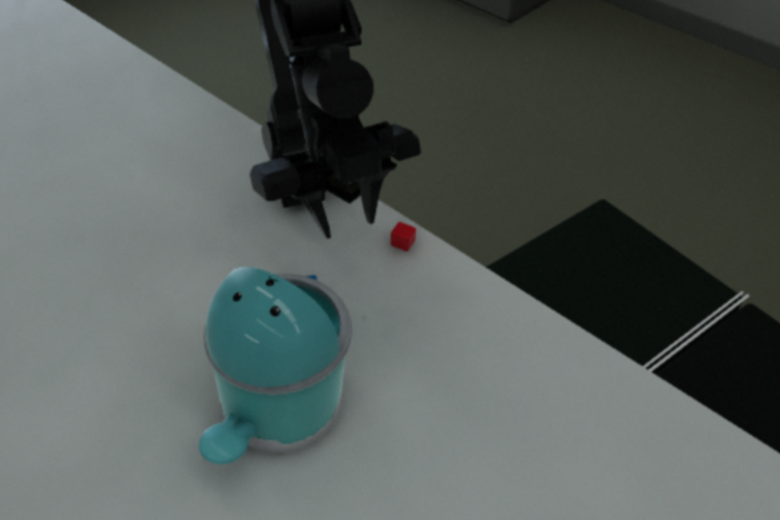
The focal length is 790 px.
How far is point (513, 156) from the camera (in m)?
2.374
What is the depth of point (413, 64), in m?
2.739
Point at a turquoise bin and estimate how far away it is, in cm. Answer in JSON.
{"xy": [278, 385], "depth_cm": 73.6}
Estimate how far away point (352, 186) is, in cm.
110.7
